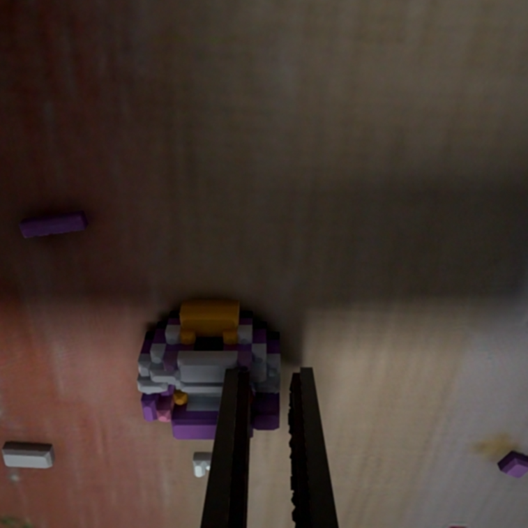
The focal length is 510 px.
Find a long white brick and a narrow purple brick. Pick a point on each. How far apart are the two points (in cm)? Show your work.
Long white brick: at (44, 450), depth ≈ 17.8 cm
Narrow purple brick: at (36, 225), depth ≈ 12.9 cm
Gap across the image ≈ 7.8 cm
Depth gap = 17.8 − 12.9 = 4.9 cm
Straight-line distance = √(gap across the image² + depth gap²) = √(7.8² + 4.9²) = 9.2 cm
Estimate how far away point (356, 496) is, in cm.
19.8
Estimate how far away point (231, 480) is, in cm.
11.0
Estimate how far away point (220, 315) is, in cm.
14.1
